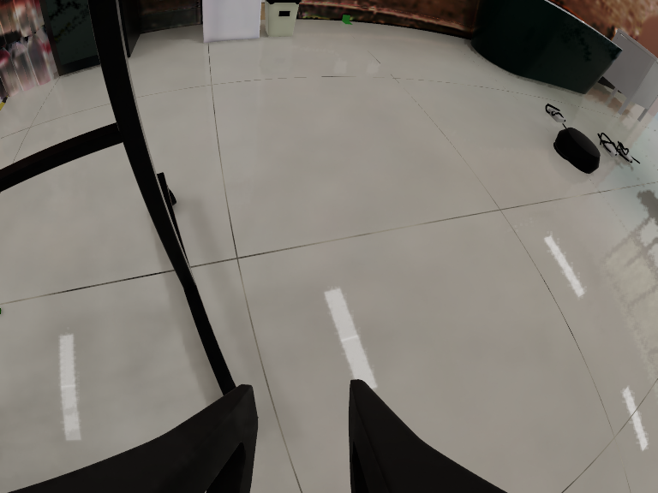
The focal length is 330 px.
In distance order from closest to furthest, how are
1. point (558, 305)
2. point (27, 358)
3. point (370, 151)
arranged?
1. point (27, 358)
2. point (558, 305)
3. point (370, 151)

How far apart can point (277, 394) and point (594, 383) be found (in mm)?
844

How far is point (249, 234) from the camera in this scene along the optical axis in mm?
754

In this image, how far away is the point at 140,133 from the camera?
0.938 ft

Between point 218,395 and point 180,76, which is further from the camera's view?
point 180,76

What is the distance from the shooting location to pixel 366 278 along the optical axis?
735 millimetres

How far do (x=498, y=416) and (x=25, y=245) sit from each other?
124.8 centimetres

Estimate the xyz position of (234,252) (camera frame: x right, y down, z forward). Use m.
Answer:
(-0.213, 0.013, 0.720)

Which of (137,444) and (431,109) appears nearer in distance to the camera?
(137,444)

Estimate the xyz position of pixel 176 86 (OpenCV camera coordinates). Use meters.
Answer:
(-0.598, -0.628, 1.083)

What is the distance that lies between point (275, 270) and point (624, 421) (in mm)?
1089

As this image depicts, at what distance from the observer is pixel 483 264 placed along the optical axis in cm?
81.1

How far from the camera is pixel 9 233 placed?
0.625m

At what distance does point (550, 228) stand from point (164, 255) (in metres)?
1.172

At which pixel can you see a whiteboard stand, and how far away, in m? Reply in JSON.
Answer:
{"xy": [165, 225], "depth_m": 0.407}

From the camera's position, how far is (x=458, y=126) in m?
1.194

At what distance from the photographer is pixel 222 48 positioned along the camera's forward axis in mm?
1315

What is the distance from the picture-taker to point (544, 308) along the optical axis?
76.2 centimetres
